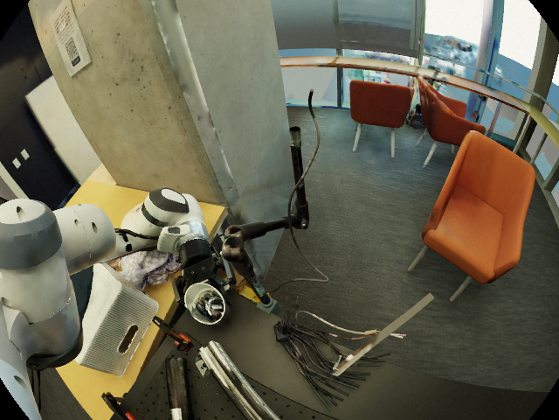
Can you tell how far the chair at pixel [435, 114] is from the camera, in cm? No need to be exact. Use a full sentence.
Measured from the camera, the chair at pixel [435, 114] is 135 cm away.
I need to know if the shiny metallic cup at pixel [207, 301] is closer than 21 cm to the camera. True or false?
False.
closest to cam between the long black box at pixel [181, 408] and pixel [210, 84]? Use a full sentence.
Comparing the long black box at pixel [181, 408] and pixel [210, 84], the smaller distance from the camera belongs to the long black box at pixel [181, 408].
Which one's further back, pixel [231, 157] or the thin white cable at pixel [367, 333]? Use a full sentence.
Of pixel [231, 157] and the thin white cable at pixel [367, 333], the one with the larger depth is pixel [231, 157].
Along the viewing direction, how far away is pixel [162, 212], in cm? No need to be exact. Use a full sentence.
Pixel [162, 212] has a depth from the camera of 48 cm.
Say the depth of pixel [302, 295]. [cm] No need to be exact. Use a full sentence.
Measured from the camera, pixel [302, 295] is 126 cm away.
